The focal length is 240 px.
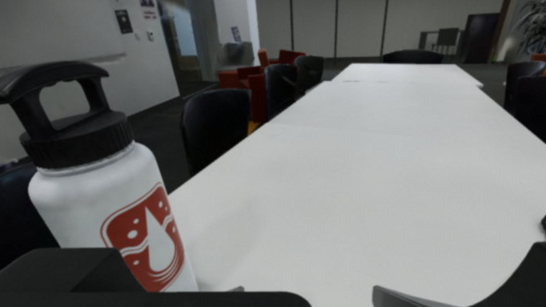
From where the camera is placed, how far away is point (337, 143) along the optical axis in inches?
26.52

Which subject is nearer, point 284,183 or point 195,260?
point 195,260

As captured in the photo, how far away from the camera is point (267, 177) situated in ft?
1.810

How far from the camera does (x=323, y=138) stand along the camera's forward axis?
715 millimetres

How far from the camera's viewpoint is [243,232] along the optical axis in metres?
0.409

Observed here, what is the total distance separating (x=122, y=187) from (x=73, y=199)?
0.099 feet

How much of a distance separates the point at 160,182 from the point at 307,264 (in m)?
0.226

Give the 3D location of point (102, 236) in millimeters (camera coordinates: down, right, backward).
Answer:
(66, -134, -204)

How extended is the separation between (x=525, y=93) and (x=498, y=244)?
1.142 metres

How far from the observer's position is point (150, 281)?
240 mm

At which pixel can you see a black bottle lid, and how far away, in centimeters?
(78, 143), 18.2 centimeters

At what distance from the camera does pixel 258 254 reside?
367 millimetres

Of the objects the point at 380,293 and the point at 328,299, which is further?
the point at 328,299

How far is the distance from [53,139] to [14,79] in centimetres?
4.1

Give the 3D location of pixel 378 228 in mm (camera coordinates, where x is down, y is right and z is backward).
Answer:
(120, 170, -389)

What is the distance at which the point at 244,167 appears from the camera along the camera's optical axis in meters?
0.603

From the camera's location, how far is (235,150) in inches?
27.23

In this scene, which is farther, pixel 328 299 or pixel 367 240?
pixel 367 240
